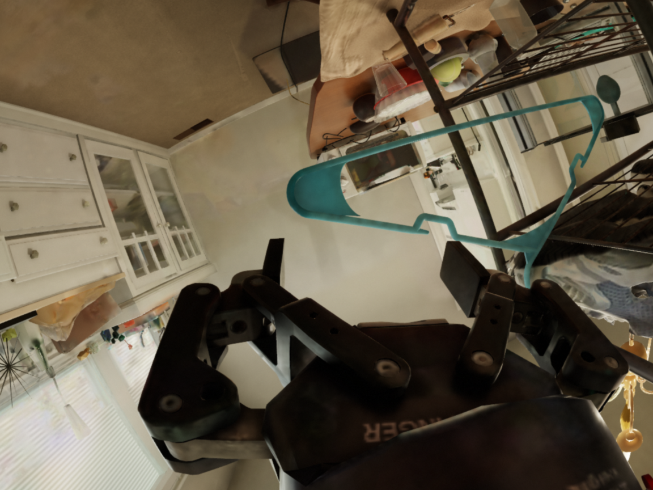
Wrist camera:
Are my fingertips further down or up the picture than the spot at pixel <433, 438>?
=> up
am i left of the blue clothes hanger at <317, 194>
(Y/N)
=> N
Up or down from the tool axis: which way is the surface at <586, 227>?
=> down
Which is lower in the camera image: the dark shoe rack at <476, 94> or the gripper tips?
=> the gripper tips
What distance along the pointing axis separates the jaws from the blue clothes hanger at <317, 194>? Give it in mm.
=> 81mm
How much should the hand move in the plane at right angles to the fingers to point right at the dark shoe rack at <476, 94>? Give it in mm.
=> right 181mm / up 93mm
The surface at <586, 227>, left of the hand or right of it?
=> right
